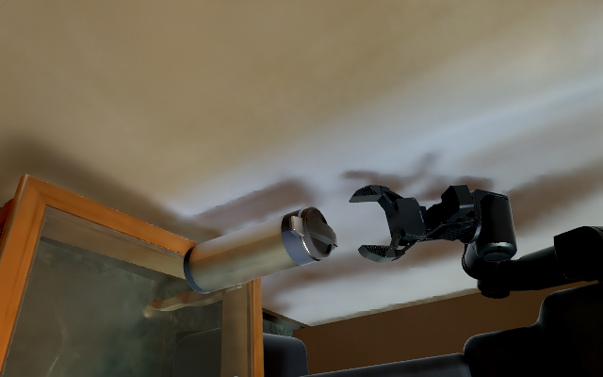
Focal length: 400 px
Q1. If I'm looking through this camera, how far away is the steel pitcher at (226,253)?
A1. 78.3 centimeters

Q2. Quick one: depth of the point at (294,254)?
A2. 72.5 centimeters

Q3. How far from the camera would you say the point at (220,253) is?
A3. 79.0 centimeters

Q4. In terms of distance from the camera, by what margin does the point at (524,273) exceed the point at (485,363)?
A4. 16.2 centimeters

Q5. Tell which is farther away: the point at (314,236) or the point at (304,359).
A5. the point at (304,359)

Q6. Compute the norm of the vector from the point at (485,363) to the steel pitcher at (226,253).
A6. 53.7 centimeters

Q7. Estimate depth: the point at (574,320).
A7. 68.0 centimeters

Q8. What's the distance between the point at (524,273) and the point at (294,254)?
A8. 56.3 centimeters

